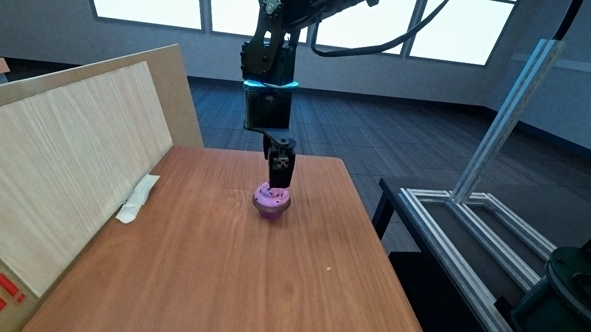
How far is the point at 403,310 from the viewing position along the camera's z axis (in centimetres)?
23.0

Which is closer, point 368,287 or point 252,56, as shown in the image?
point 252,56

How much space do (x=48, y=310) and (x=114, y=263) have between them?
0.169 feet

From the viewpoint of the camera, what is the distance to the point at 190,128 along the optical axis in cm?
55.1

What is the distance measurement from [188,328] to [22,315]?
0.129m

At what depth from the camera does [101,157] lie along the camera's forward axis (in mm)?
274

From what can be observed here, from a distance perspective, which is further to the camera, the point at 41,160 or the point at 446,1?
the point at 41,160

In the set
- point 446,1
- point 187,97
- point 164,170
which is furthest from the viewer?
point 187,97

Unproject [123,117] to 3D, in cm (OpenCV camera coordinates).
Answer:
(-23.1, -6.5, 31.4)

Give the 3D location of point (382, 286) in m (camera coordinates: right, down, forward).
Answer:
(0.092, 0.128, 0.249)

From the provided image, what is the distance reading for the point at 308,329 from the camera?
0.206 metres

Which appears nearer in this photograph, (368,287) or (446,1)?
(446,1)

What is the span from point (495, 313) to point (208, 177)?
40.7 cm

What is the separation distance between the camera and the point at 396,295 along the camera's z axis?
9.52 inches

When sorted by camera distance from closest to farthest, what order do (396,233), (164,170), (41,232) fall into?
1. (41,232)
2. (164,170)
3. (396,233)

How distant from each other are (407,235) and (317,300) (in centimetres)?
124.6

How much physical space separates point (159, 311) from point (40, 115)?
0.201 metres

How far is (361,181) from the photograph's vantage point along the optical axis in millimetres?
1711

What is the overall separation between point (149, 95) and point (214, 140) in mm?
1670

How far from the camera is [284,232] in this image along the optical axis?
0.297m

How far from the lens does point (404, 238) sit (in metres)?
1.272

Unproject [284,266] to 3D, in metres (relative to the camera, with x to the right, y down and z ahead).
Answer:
(-0.012, 0.110, 0.256)

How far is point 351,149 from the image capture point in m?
2.153
